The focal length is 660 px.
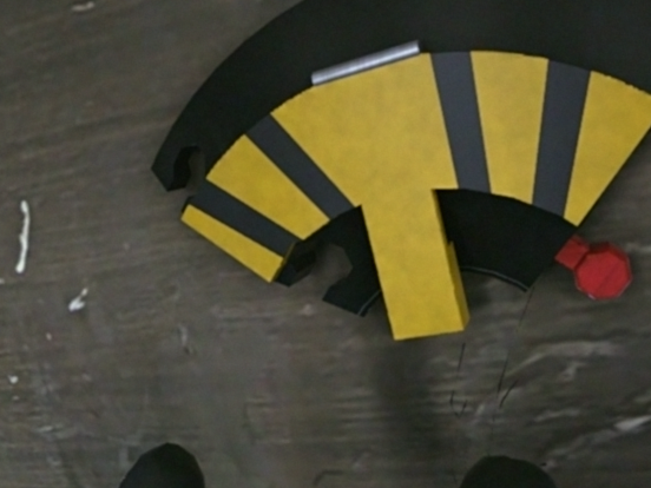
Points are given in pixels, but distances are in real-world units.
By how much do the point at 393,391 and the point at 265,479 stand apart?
6.3cm

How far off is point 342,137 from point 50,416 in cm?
18.1

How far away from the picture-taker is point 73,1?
0.228 meters

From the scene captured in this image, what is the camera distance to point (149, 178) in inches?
9.09

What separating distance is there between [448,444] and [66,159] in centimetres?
16.7

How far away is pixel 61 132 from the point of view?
0.241 meters

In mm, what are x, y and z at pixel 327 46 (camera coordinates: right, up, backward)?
(1, 55, -184)

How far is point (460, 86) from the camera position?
0.163m

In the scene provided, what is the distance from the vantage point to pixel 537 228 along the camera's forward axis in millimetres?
170

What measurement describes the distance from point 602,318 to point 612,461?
44 millimetres

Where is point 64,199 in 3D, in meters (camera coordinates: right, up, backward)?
(-0.096, 0.016, -0.247)

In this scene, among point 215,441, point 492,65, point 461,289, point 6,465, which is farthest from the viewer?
point 6,465

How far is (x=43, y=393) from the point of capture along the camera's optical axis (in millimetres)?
272

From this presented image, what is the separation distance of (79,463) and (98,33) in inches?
6.66

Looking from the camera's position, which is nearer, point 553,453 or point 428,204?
point 428,204

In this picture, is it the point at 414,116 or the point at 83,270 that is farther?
the point at 83,270

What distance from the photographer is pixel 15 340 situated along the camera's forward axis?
271 mm

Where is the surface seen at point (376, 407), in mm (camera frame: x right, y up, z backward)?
(17, -54, -216)

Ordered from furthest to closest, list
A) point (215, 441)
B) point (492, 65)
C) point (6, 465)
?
1. point (6, 465)
2. point (215, 441)
3. point (492, 65)

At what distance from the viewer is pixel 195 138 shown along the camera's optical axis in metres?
0.208

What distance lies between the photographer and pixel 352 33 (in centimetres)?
18.1

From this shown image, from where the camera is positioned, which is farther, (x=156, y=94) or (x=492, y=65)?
(x=156, y=94)

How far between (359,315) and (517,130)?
7.7 cm
